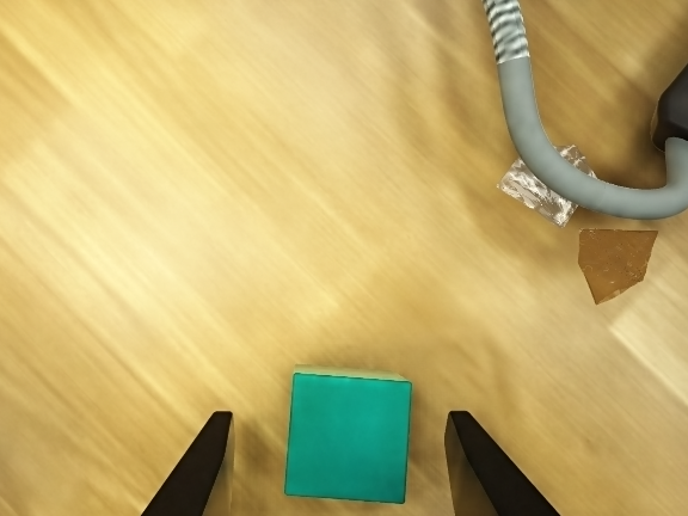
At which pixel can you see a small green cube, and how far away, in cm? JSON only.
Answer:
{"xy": [327, 418], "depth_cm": 13.1}

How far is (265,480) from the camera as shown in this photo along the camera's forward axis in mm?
155

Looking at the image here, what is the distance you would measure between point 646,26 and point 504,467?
4.87 inches

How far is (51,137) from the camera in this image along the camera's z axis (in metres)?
0.16

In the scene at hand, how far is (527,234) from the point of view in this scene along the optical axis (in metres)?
0.17

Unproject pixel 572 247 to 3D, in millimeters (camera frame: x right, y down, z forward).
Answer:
(59, -3, 165)

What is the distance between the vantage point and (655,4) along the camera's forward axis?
17.3cm

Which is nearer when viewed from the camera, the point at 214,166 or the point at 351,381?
the point at 351,381

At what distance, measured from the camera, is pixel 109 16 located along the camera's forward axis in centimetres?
16.2

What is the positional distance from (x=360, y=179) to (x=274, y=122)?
2.7 cm

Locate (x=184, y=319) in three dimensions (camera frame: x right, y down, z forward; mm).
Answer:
(-41, 16, 157)

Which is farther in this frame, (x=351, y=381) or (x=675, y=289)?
(x=675, y=289)

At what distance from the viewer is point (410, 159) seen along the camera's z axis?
164 mm

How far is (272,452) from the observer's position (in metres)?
0.15

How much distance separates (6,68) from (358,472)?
135mm

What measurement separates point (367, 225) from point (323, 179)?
16mm

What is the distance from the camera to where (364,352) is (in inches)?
6.26

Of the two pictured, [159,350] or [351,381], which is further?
[159,350]
